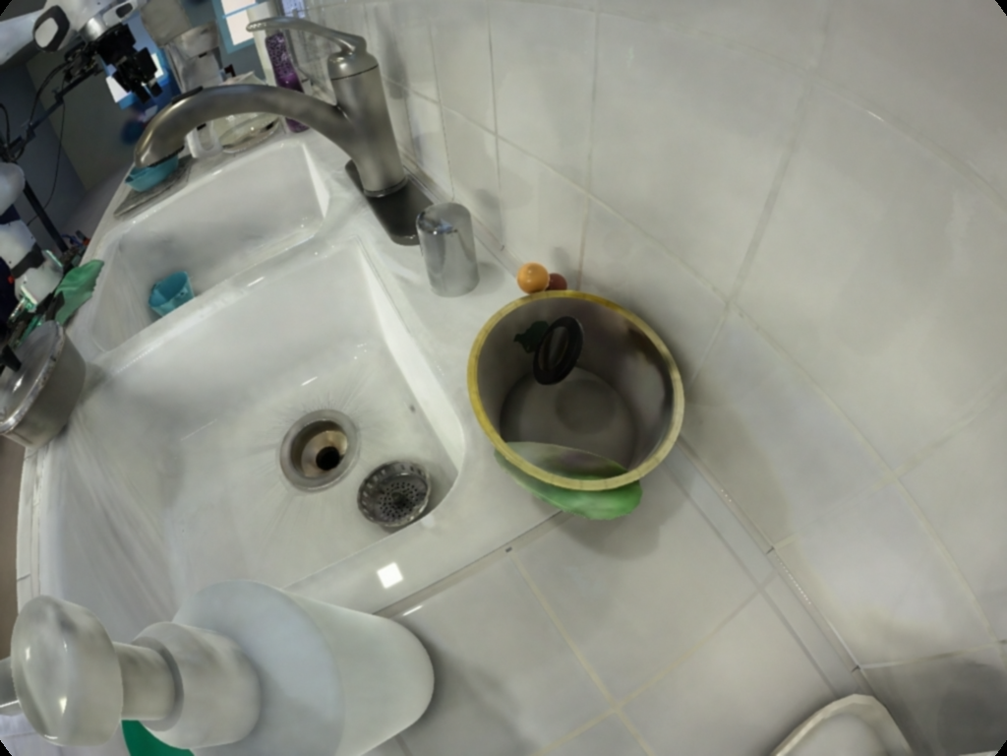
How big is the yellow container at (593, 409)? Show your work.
Real size: about 12.1 cm
Opposite edges: (474, 341), (668, 452)
Size in pixels = sqrt((668 - 474)^2 + (452 - 341)^2) = 224 px
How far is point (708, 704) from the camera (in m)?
0.170
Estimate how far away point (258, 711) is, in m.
0.074
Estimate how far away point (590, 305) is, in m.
0.261
